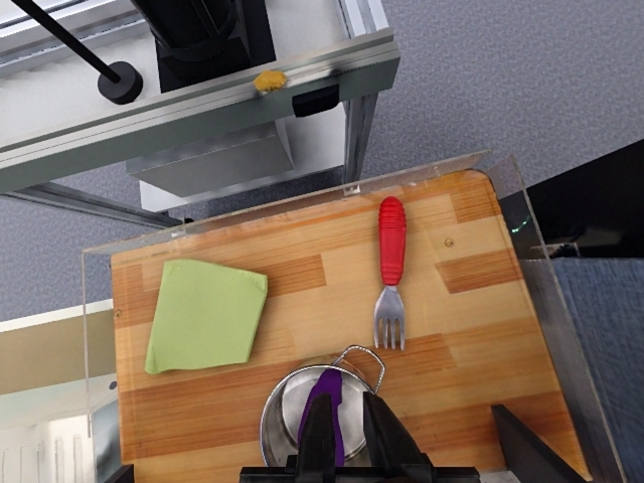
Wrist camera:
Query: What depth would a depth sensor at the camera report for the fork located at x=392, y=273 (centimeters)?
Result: 16.7 centimetres
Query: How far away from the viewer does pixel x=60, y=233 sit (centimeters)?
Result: 80.6 centimetres
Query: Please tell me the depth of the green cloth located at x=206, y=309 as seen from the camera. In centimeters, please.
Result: 18.0 centimetres
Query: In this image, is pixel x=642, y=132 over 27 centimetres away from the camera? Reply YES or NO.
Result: YES
